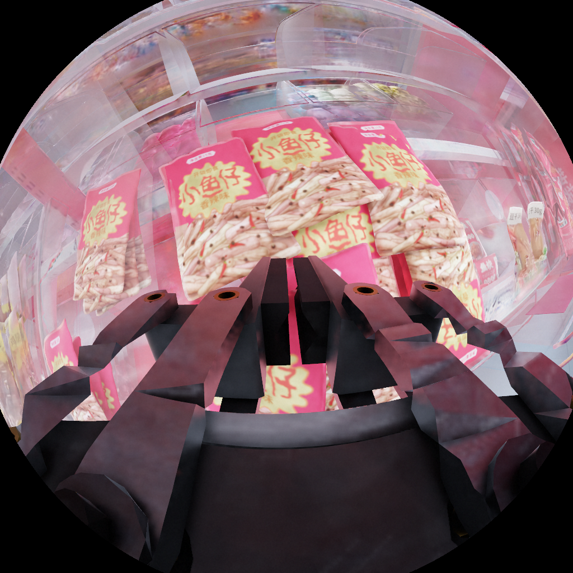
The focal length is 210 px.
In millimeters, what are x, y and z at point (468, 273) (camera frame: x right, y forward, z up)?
(140, 124, 10)

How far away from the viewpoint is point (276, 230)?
0.388ft

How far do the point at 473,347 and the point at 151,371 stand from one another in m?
0.19

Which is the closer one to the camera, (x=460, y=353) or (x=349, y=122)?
(x=460, y=353)

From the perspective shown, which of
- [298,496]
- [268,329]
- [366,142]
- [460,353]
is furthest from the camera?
[366,142]

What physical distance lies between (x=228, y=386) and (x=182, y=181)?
15.9 centimetres

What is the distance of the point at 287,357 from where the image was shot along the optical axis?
0.205ft

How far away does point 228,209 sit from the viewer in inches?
5.04

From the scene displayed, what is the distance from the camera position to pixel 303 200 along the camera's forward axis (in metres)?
0.12

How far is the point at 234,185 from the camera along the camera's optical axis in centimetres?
12.7

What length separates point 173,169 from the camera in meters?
0.15

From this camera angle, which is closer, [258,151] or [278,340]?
[278,340]

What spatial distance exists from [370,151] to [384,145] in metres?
0.02

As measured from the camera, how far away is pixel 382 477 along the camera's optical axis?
0.01 m

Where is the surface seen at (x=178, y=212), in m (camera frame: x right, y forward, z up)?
(-0.083, 0.143, 0.056)

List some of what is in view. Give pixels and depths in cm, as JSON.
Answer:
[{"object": "little fish packet", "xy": [421, 210], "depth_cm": 12.1}]

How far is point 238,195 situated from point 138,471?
139 millimetres

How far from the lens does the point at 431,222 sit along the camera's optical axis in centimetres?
11.9
